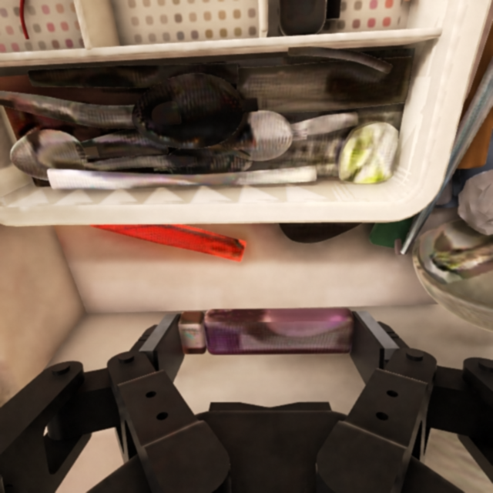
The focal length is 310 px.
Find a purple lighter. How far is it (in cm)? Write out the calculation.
Position in the image: (263, 340)
Opposite edges: (179, 332), (354, 330)
Size in the image = √((354 − 179)² + (332 − 330)²) = 175 px
Real size ≈ 7.6 cm
Depth = focal length × real size / size in the image = 310 × 7.6 / 175 = 13.5 cm
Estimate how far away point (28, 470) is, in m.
0.074
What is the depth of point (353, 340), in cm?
13.6
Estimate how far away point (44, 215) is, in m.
0.138
